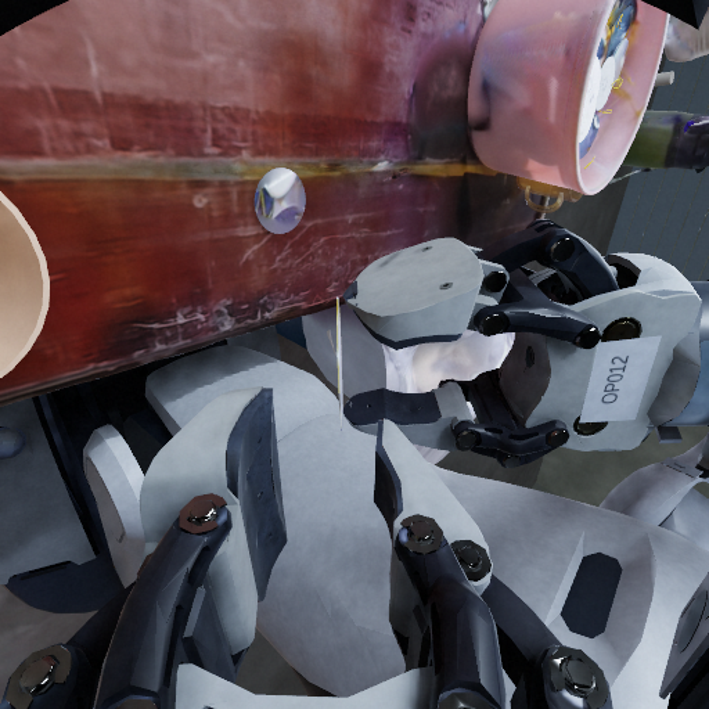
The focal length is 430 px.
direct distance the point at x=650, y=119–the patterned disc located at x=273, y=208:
53.5 cm
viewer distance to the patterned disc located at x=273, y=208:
35.3 cm
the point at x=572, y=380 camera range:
15.4 cm
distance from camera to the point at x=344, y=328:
86.5 cm
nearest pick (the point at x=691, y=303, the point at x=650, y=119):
the point at x=691, y=303
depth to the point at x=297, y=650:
32.5 cm
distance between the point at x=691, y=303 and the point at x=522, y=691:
12.8 cm
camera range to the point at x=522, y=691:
7.4 cm
